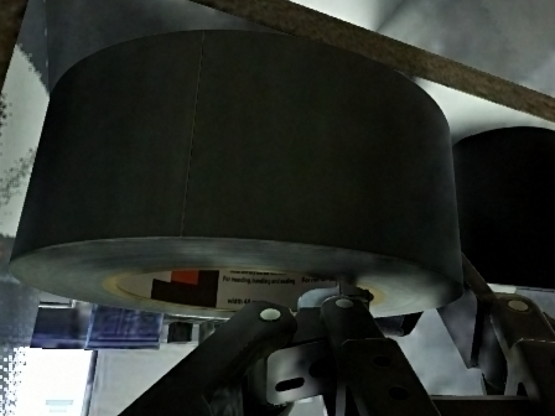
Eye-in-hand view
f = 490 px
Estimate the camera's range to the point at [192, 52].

The depth is 10.8 cm.

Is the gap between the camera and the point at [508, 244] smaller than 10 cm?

nope

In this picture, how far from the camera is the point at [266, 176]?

9.7 cm, roughly.

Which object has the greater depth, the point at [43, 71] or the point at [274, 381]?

The point at [43, 71] is farther.

